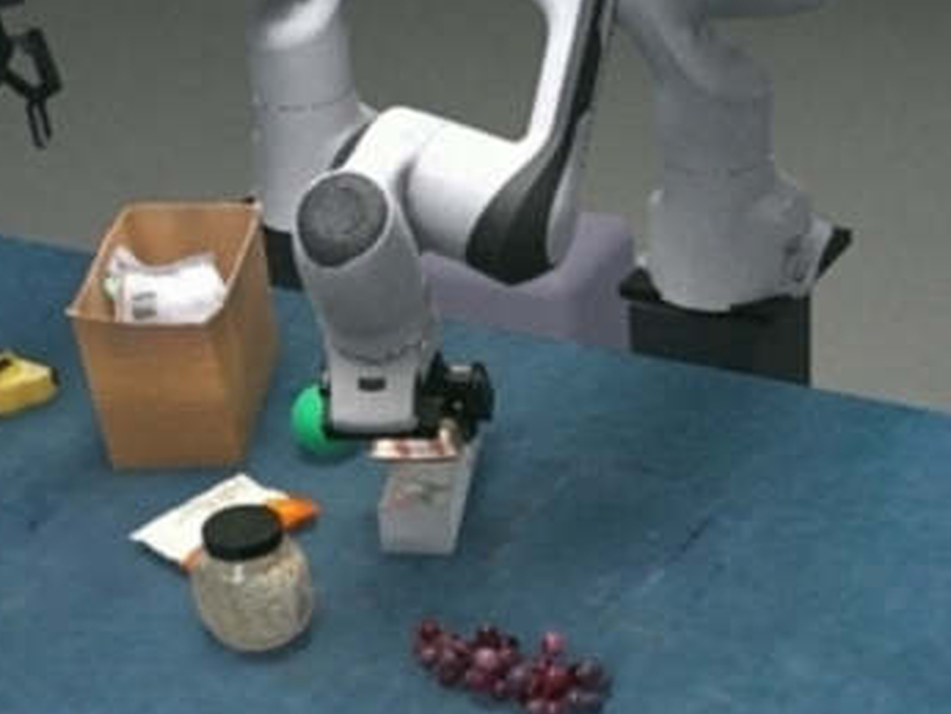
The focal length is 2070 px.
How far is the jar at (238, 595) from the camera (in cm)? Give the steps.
True size ≈ 9.5 cm
Edge pixels: (195, 600), (311, 589)
Size in the image = √((311 − 195)² + (600 − 589)²) = 117 px
Distance from the camera = focal length × true size ÷ size in the image = 2070 × 9.5 ÷ 117 = 168.1 cm
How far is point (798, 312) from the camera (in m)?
2.131
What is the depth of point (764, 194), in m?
2.026
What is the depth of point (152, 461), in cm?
189.8
